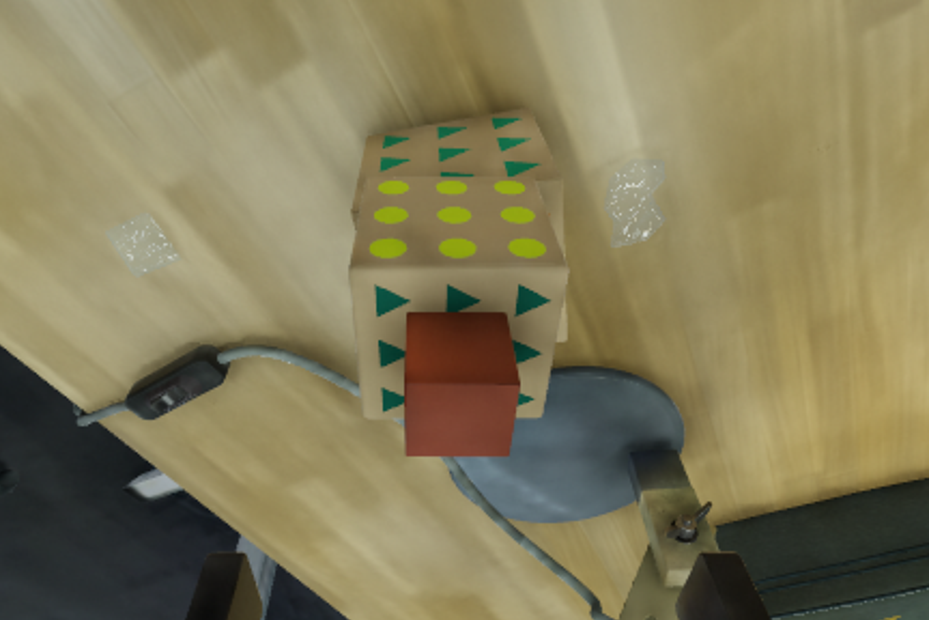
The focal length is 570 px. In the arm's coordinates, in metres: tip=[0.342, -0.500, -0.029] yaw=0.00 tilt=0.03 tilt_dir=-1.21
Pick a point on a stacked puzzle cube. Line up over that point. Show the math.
Stacked puzzle cube: at (495, 220)
Going straight down, the gripper lands at: (462, 456)
Gap right in the image ≈ 0.010 m
Gap up in the image ≈ 0.037 m
Image right, in the arm's axes = (cos(yaw), sin(yaw)) = (cos(0.00), sin(0.00)) = (1.000, 0.000)
Image up, in the arm's axes = (-sin(yaw), cos(yaw)) = (0.000, 1.000)
Move = gap right × image right + gap up × image up = 0.010 × (1.000, 0.000) + 0.037 × (0.000, 1.000) = (0.010, 0.037) m
Goal = tip + move = (0.342, -0.500) + (0.010, 0.037) = (0.352, -0.463) m
Length of the move = √(0.010² + 0.037²) = 0.038 m
Lined up already (within 0.02 m)? 0.038 ≥ 0.02, so no
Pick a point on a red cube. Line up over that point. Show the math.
Red cube: at (478, 386)
Going straight down, the gripper lands at: (462, 456)
Gap right in the image ≈ 0.002 m
Gap up in the image ≈ 0.024 m
Image right, in the arm's axes = (cos(yaw), sin(yaw)) = (cos(0.00), sin(0.00)) = (1.000, 0.000)
Image up, in the arm's axes = (-sin(yaw), cos(yaw)) = (0.000, 1.000)
Move = gap right × image right + gap up × image up = 0.002 × (1.000, 0.000) + 0.024 × (0.000, 1.000) = (0.002, 0.024) m
Goal = tip + move = (0.342, -0.500) + (0.002, 0.024) = (0.344, -0.476) m
Length of the move = √(0.002² + 0.024²) = 0.024 m
Lined up already (within 0.02 m)? 0.024 ≥ 0.02, so no
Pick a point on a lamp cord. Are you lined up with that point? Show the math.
Lamp cord: at (450, 463)
Going straight down, the gripper lands at: (462, 456)
Gap right in the image ≈ 0.005 m, ignoring height (the point only appears left of the landing spot because of the viewpoint)
Gap up in the image ≈ -0.161 m
Image right, in the arm's axes = (cos(yaw), sin(yaw)) = (cos(0.00), sin(0.00)) = (1.000, 0.000)
Image up, in the arm's axes = (-sin(yaw), cos(yaw)) = (0.000, 1.000)
Move = gap right × image right + gap up × image up = 0.005 × (1.000, 0.000) + (-0.161) × (0.000, 1.000) = (0.005, -0.161) m
Goal = tip + move = (0.342, -0.500) + (0.005, -0.161) = (0.347, -0.661) m
Length of the move = √(0.005² + (-0.161)²) = 0.161 m
Lined up (within 0.02 m)? 0.161 ≥ 0.02, so no
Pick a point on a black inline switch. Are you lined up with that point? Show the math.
Black inline switch: at (179, 373)
Going straight down, the gripper lands at: (462, 456)
Gap right in the image ≈ -0.140 m
Gap up in the image ≈ -0.098 m, ignoring height (the point only appears above the landing spot because of the viewpoint)
Image right, in the arm's axes = (cos(yaw), sin(yaw)) = (cos(0.00), sin(0.00)) = (1.000, 0.000)
Image up, in the arm's axes = (-sin(yaw), cos(yaw)) = (0.000, 1.000)
Move = gap right × image right + gap up × image up = -0.140 × (1.000, 0.000) + (-0.098) × (0.000, 1.000) = (-0.140, -0.098) m
Goal = tip + move = (0.342, -0.500) + (-0.140, -0.098) = (0.202, -0.598) m
Length of the move = √((-0.140)² + (-0.098)²) = 0.171 m
Lined up (within 0.02 m)? 0.171 ≥ 0.02, so no
